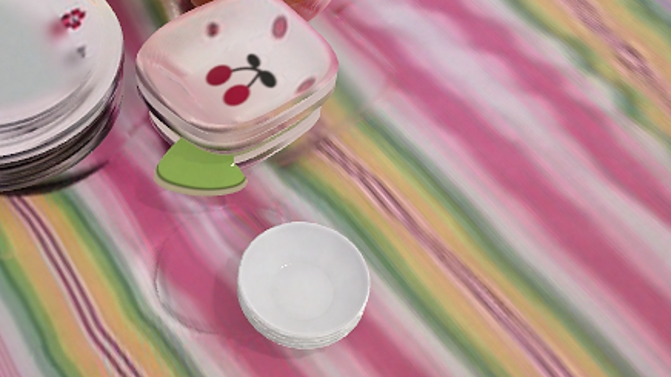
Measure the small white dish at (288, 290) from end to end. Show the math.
True size: about 7.8 cm
Opposite edges: (238, 280), (369, 280)
Apparent size = 369 - 238 = 131 px
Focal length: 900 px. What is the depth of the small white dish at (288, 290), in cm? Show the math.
Depth = focal length * true size / apparent size = 900 * 7.8 / 131 = 53.6 cm
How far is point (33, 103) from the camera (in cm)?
57.9
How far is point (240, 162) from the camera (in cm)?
58.4
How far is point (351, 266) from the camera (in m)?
0.55
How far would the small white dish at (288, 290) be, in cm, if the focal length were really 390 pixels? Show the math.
Depth = focal length * true size / apparent size = 390 * 7.8 / 131 = 23.2 cm
